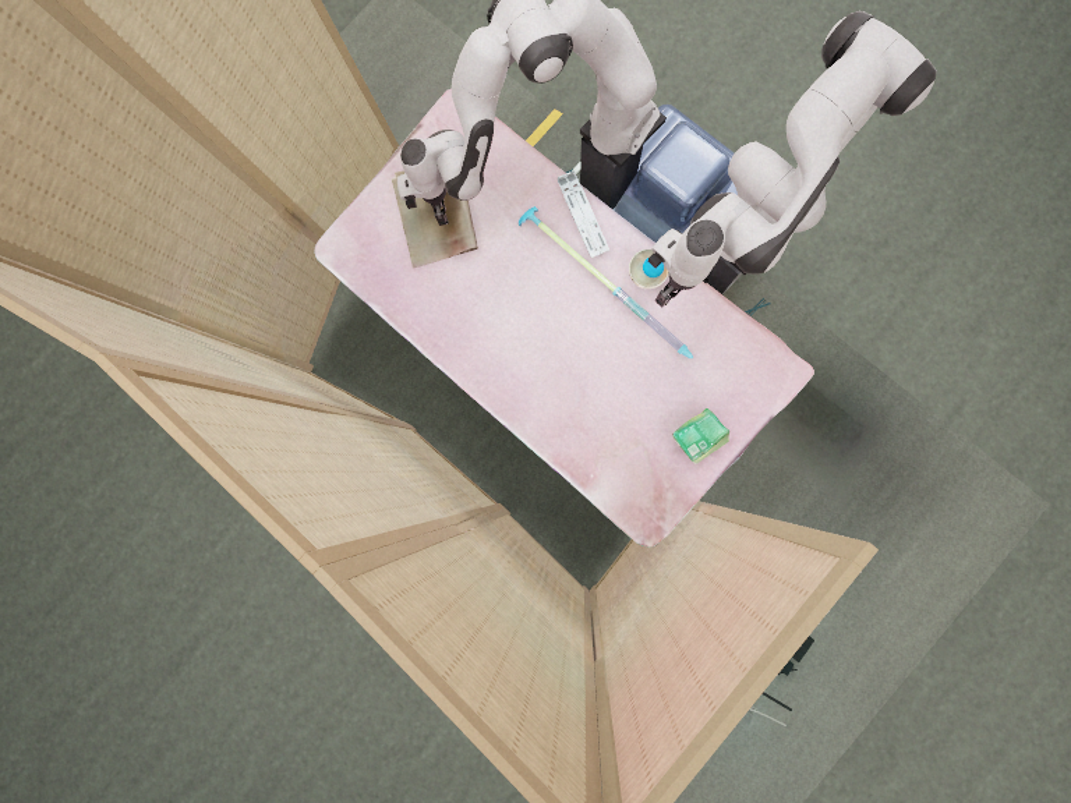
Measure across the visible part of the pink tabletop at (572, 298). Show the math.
Physical size ≈ 71.2 cm
Edges: (480, 405), (635, 227)
Size in the image = √((635 − 480)² + (405 − 227)²) = 236 px
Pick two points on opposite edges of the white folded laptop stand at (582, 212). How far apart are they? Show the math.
Physical size ≈ 27.4 cm
Edges: (565, 174), (600, 253)
Size in the image = √((600 − 565)² + (253 − 174)²) = 86 px
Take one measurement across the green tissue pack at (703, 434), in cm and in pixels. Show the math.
Physical size ≈ 13.4 cm
Edges: (681, 450), (720, 422)
Size in the image = √((720 − 681)² + (450 − 422)²) = 48 px
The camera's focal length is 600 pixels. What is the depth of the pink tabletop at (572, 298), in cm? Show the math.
Depth = focal length × physical size ÷ size in the image = 600 × 71.2 ÷ 236 = 181.0 cm
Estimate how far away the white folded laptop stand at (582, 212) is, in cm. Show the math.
Depth = focal length × physical size ÷ size in the image = 600 × 27.4 ÷ 86 = 191.2 cm
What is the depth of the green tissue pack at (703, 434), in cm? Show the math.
Depth = focal length × physical size ÷ size in the image = 600 × 13.4 ÷ 48 = 167.5 cm
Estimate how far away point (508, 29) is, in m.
1.253
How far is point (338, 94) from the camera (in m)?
2.078
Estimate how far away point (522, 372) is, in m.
1.784
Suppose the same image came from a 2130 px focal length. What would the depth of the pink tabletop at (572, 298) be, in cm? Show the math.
Depth = focal length × physical size ÷ size in the image = 2130 × 71.2 ÷ 236 = 642.6 cm
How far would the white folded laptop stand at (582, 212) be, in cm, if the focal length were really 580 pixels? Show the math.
Depth = focal length × physical size ÷ size in the image = 580 × 27.4 ÷ 86 = 184.8 cm
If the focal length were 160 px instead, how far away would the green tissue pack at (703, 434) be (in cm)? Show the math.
Depth = focal length × physical size ÷ size in the image = 160 × 13.4 ÷ 48 = 44.7 cm
